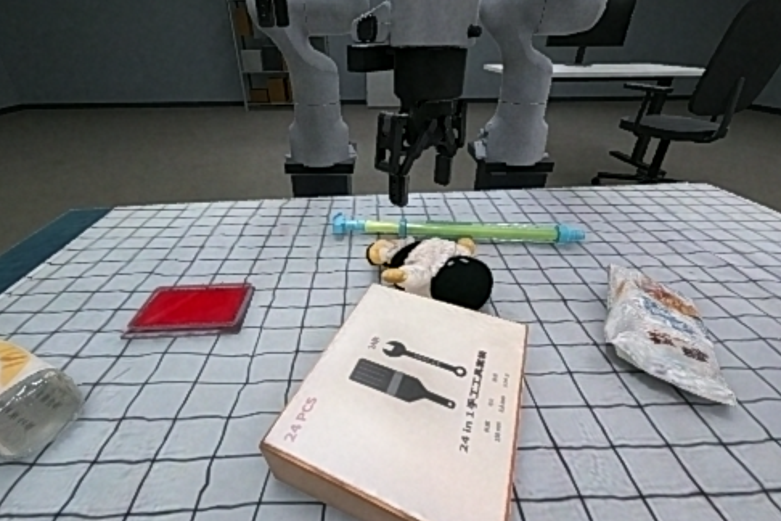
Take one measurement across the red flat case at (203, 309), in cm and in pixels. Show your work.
Real span: about 13.0 cm
Opposite edges: (136, 312), (249, 307)
Apparent span = sqrt((249 - 136)^2 + (312 - 307)^2) = 113 px
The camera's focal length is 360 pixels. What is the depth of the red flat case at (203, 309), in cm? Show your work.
Distance = focal length * real span / apparent span = 360 * 13.0 / 113 = 41.4 cm
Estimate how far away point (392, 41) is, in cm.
34.9
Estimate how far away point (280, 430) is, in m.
0.259
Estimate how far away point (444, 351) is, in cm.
32.6
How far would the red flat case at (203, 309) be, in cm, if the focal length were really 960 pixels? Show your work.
Distance = focal length * real span / apparent span = 960 * 13.0 / 113 = 110.4 cm
